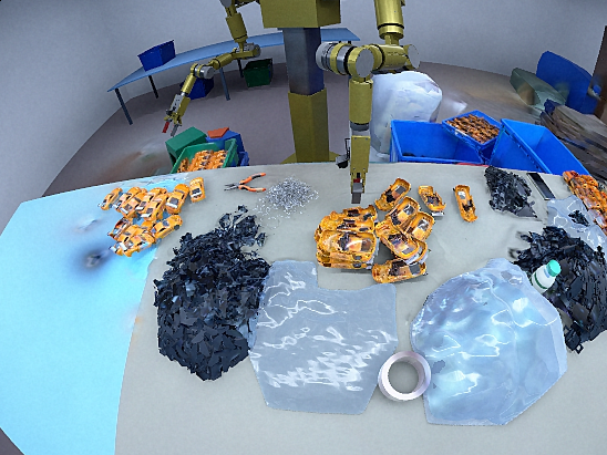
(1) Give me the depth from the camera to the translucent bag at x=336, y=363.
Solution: Roughly 48.0 centimetres
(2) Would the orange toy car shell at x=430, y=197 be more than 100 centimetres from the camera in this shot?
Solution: No
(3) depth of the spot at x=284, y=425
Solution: Roughly 42.5 centimetres
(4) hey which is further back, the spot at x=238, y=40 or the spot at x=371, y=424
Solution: The spot at x=238, y=40
